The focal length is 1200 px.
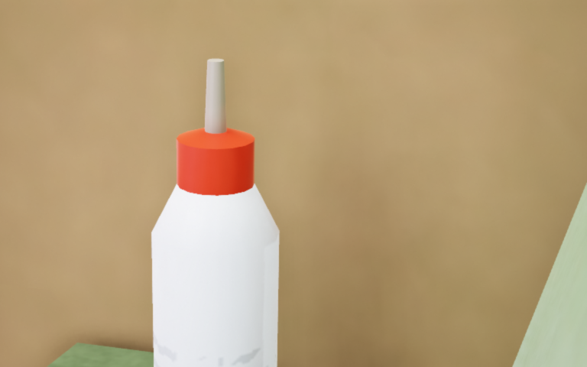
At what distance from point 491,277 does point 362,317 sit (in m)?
0.049

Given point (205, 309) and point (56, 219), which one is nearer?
point (205, 309)

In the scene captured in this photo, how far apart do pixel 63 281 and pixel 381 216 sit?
0.125 meters

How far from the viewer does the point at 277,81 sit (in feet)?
1.362

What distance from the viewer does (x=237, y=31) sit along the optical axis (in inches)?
16.29

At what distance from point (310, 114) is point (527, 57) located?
0.249 ft

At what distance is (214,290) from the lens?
1.187 ft

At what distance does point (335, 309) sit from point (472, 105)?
0.090 meters

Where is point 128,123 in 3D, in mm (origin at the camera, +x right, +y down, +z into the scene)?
(-59, -22, 432)

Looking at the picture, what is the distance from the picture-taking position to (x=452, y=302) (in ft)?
1.385

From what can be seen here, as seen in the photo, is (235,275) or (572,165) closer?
(235,275)

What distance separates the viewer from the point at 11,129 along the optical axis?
443mm

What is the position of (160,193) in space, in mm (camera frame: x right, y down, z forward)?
(-48, 3, 437)

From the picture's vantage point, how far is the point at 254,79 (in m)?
0.417

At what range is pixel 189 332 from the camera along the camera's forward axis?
0.367m

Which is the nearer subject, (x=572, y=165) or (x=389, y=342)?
(x=572, y=165)

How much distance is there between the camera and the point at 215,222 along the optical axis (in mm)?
360
